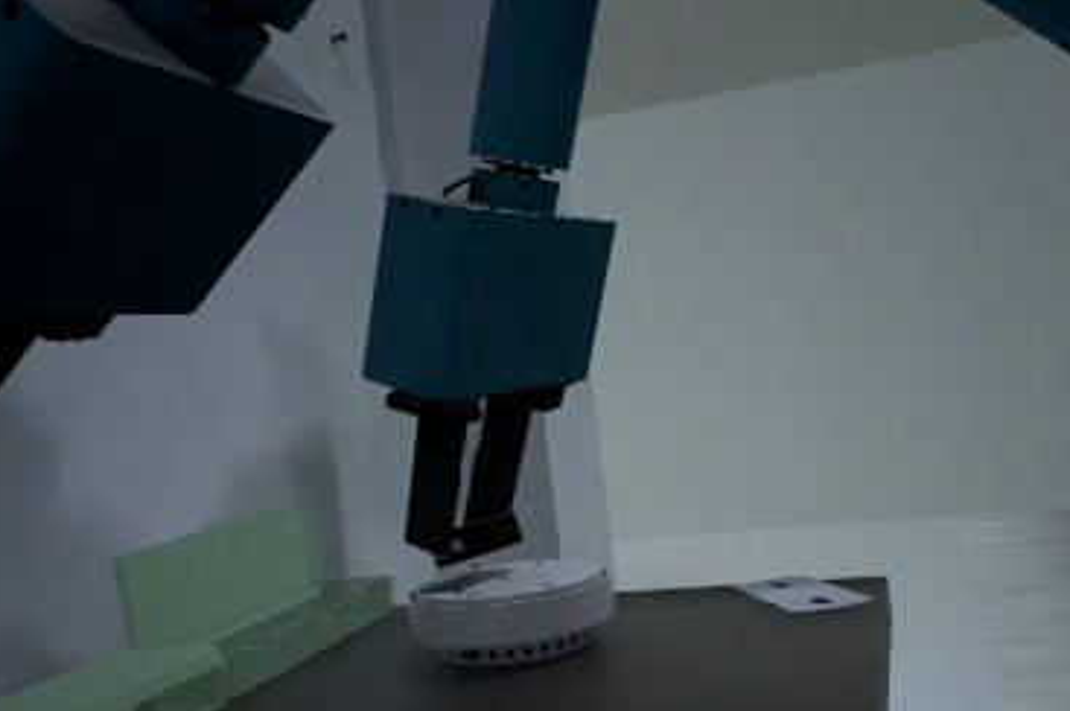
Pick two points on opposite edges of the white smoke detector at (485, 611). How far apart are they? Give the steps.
Actual span ≈ 9.9 cm
Edges: (408, 611), (615, 611)
Apparent span = 615 - 408 = 207 px
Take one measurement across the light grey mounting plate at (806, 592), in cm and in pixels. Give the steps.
Actual span ≈ 6.2 cm
Edges: (746, 595), (865, 595)
Apparent span = 865 - 746 = 119 px
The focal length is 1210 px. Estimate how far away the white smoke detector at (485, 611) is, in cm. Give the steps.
Depth = focal length · actual span / apparent span = 1210 · 9.9 / 207 = 57.9 cm
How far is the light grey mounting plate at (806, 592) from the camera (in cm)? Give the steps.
Depth = focal length · actual span / apparent span = 1210 · 6.2 / 119 = 63.0 cm
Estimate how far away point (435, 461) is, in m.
0.574
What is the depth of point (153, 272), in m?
0.373
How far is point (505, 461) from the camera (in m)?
0.618
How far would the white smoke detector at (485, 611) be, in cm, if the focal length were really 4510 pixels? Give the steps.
Depth = focal length · actual span / apparent span = 4510 · 9.9 / 207 = 215.7 cm
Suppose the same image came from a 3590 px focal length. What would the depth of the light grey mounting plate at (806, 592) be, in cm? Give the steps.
Depth = focal length · actual span / apparent span = 3590 · 6.2 / 119 = 187.0 cm
